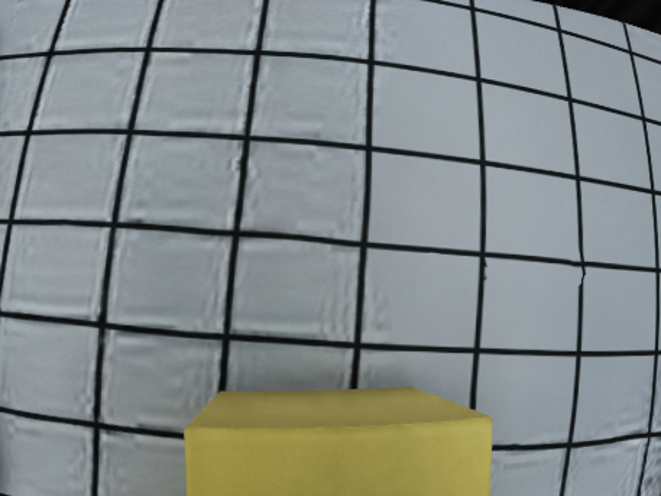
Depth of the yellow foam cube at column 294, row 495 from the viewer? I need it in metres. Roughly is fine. 0.10 m.
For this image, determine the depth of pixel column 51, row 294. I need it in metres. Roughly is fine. 0.17 m.
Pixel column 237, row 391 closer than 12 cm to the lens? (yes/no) No.
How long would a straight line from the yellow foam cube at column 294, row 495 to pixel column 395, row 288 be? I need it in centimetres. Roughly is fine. 10 cm.
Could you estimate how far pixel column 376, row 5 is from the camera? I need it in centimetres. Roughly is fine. 20 cm.
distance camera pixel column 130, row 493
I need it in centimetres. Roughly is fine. 16 cm.
